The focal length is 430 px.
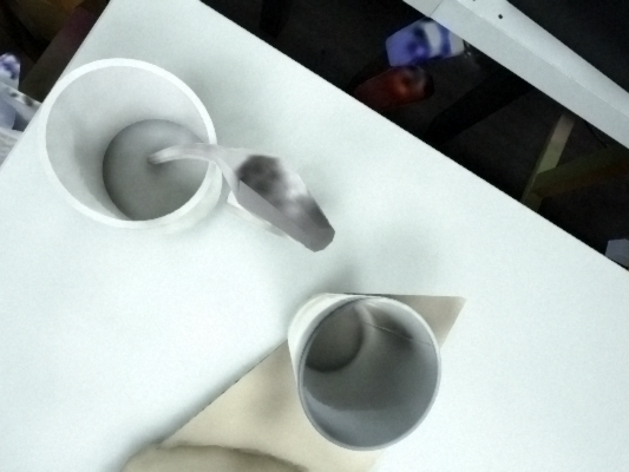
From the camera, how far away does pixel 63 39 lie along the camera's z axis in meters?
0.791

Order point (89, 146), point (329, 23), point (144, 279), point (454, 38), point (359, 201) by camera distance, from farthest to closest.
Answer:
point (329, 23)
point (454, 38)
point (359, 201)
point (144, 279)
point (89, 146)

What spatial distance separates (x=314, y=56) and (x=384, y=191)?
1.180m

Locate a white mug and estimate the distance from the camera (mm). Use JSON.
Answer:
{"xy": [158, 110], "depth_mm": 229}

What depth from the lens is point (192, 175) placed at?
248mm

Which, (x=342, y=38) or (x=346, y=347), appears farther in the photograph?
(x=342, y=38)

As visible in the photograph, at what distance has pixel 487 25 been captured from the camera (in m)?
0.413

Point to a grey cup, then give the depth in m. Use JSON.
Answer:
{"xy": [382, 395], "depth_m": 0.204}

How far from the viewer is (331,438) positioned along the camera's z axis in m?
0.163

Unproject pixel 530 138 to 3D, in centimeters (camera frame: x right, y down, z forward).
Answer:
(75.0, -33.7, 146.8)

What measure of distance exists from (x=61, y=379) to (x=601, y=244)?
5.580 ft

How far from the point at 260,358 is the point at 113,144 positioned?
147 millimetres

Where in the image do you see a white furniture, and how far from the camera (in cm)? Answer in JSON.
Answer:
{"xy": [578, 79], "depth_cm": 42.5}

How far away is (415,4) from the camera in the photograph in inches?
16.93

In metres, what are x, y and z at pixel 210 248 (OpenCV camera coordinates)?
(-0.061, 0.007, 0.254)

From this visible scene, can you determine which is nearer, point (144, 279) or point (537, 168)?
point (144, 279)

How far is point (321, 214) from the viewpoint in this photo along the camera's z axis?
132 millimetres

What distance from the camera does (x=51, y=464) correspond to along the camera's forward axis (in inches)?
9.14

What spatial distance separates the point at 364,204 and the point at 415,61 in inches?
35.19

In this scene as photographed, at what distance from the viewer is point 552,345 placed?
0.979ft
